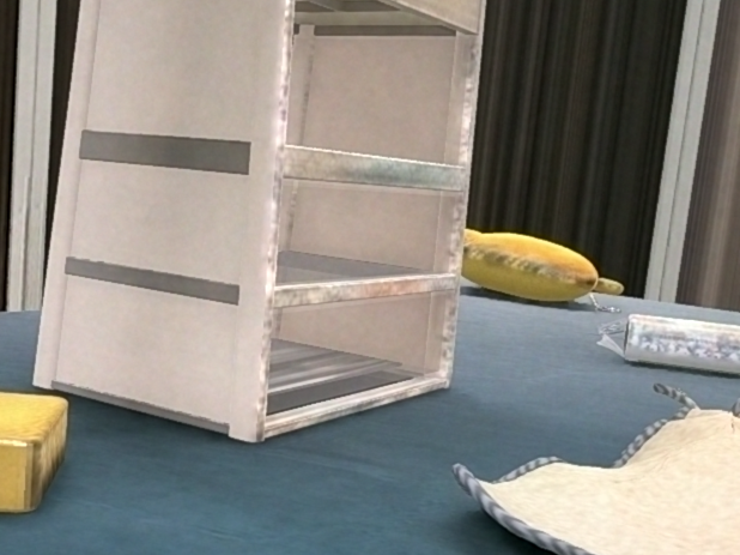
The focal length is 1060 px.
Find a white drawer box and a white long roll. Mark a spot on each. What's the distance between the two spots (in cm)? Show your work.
White drawer box: pixel (205, 228), depth ≈ 47.8 cm
White long roll: pixel (663, 341), depth ≈ 78.5 cm
Gap in the image plane ≈ 32.2 cm
Depth gap = 78.5 − 47.8 = 30.7 cm
Straight-line distance = √(gap in the image plane² + depth gap²) = √(32.2² + 30.7²) = 44.5 cm
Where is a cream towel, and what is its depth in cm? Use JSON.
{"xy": [674, 471], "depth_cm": 39.6}
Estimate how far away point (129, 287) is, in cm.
50.7
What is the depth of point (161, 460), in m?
0.431
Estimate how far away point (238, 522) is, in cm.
36.5
